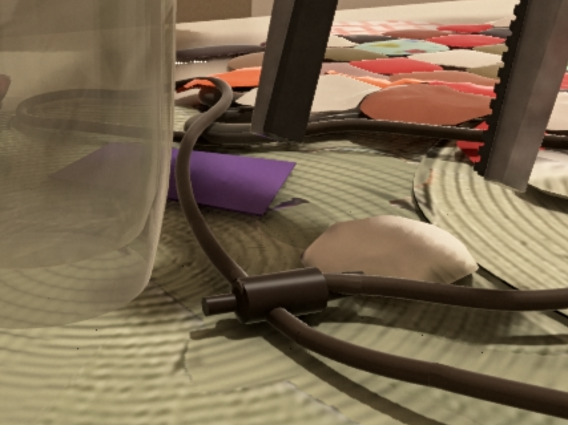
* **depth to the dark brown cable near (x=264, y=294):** 22.8 cm
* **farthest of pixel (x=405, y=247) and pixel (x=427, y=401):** pixel (x=405, y=247)
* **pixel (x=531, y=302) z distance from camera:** 23.3 cm
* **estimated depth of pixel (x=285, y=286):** 23.1 cm
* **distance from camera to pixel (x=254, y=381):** 20.9 cm
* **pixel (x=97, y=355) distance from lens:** 21.5 cm
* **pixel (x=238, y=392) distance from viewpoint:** 20.4 cm
